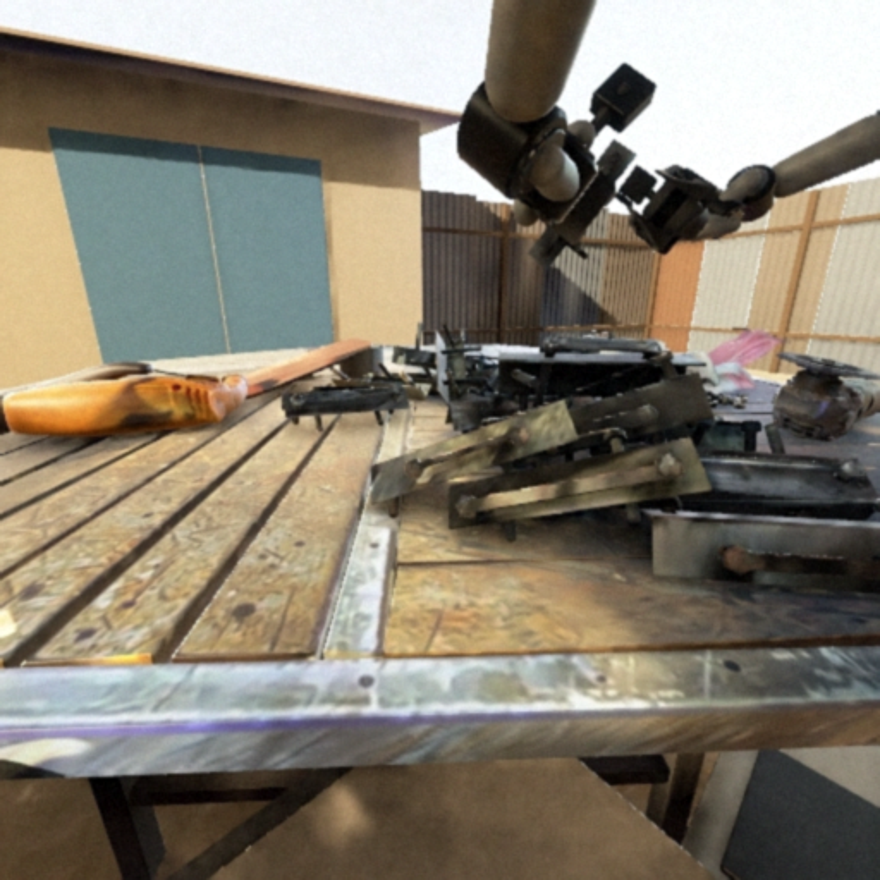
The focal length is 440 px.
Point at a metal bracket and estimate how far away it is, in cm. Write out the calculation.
Position in the image: (641, 476)
Edge pixels: (448, 504), (701, 462)
Span in the image = √((701 - 448)² + (504 - 462)²) = 256 px
Actual span ≈ 14.9 cm
Depth = focal length × actual span / span in the image = 440 × 14.9 / 256 = 25.6 cm
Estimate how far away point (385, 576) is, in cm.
24.0
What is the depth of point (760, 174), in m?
0.658
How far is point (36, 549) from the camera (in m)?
0.267
